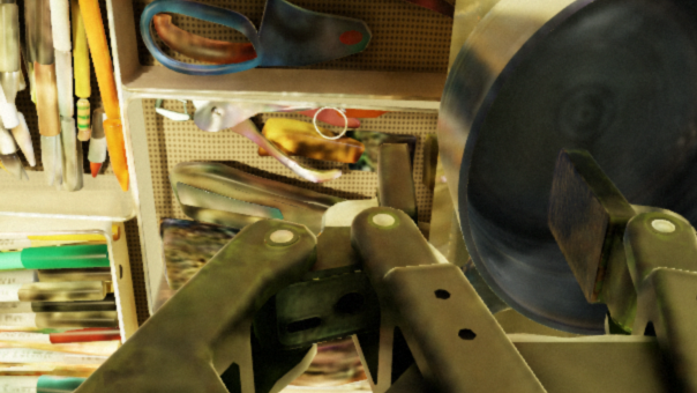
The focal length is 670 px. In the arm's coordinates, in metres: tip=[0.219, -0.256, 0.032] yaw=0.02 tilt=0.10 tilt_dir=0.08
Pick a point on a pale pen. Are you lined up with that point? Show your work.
Pale pen: at (59, 31)
Spot straight below the gripper: (456, 149)
Offset right in the picture ≈ -0.157 m
Offset up in the picture ≈ -0.010 m (as if seen from straight overhead; perspective puts the point's pixel above the landing spot)
Picture right, in the arm's axes = (cos(yaw), sin(yaw)) = (cos(0.02), sin(0.02)) = (1.000, 0.020)
Picture up, in the arm's axes = (-sin(yaw), cos(yaw)) = (-0.020, 1.000)
Move = offset right × picture right + offset up × picture up = -0.157 × (1.000, 0.020) + (-0.010) × (-0.020, 1.000) = (-0.157, -0.013) m
Goal = tip + move = (0.219, -0.256) + (-0.157, -0.013) = (0.062, -0.269) m
Distance to move = √((-0.157)² + (-0.013)²) = 0.158 m
Lined up (within 0.02 m)? 0.158 ≥ 0.02, so no
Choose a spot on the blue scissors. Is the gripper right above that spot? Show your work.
Blue scissors: at (279, 35)
Spot straight below the gripper: (456, 149)
Offset right in the picture ≈ -0.047 m
Offset up in the picture ≈ -0.015 m (as if seen from straight overhead; perspective puts the point's pixel above the landing spot)
Picture right, in the arm's axes = (cos(yaw), sin(yaw)) = (cos(0.02), sin(0.02)) = (1.000, 0.020)
Picture up, in the arm's axes = (-sin(yaw), cos(yaw)) = (-0.020, 1.000)
Move = offset right × picture right + offset up × picture up = -0.047 × (1.000, 0.020) + (-0.015) × (-0.020, 1.000) = (-0.047, -0.016) m
Goal = tip + move = (0.219, -0.256) + (-0.047, -0.016) = (0.172, -0.272) m
Distance to move = √((-0.047)² + (-0.016)²) = 0.050 m
Lined up (within 0.02 m)? 0.050 ≥ 0.02, so no
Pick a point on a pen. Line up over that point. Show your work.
Pen: at (46, 125)
Spot straight below the gripper: (456, 149)
Offset right in the picture ≈ -0.173 m
Offset up in the picture ≈ -0.061 m (as if seen from straight overhead; perspective puts the point's pixel above the landing spot)
Picture right, in the arm's axes = (cos(yaw), sin(yaw)) = (cos(0.02), sin(0.02)) = (1.000, 0.020)
Picture up, in the arm's axes = (-sin(yaw), cos(yaw)) = (-0.020, 1.000)
Move = offset right × picture right + offset up × picture up = -0.173 × (1.000, 0.020) + (-0.061) × (-0.020, 1.000) = (-0.172, -0.064) m
Goal = tip + move = (0.219, -0.256) + (-0.172, -0.064) = (0.047, -0.320) m
Distance to move = √((-0.172)² + (-0.064)²) = 0.184 m
Already lined up (within 0.02 m)? 0.184 ≥ 0.02, so no
